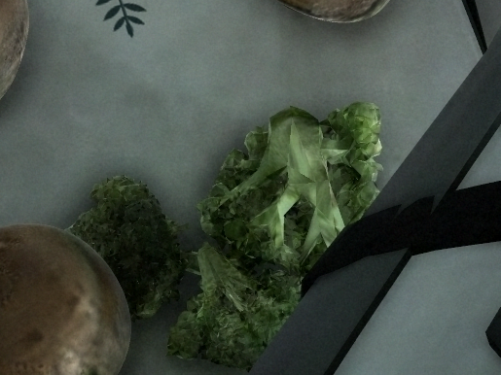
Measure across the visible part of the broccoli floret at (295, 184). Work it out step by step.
Actual span ≈ 6.1 cm
Edge pixels: (231, 254), (370, 103)
Apparent span = √((370 - 231)² + (254 - 103)²) = 205 px
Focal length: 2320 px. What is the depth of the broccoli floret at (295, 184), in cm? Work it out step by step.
Distance from the camera = focal length × actual span / apparent span = 2320 × 6.1 / 205 = 69.0 cm
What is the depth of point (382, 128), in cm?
73.0
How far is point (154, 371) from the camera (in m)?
0.689
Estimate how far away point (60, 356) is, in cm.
64.2
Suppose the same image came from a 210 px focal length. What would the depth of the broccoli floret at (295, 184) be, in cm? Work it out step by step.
Distance from the camera = focal length × actual span / apparent span = 210 × 6.1 / 205 = 6.2 cm
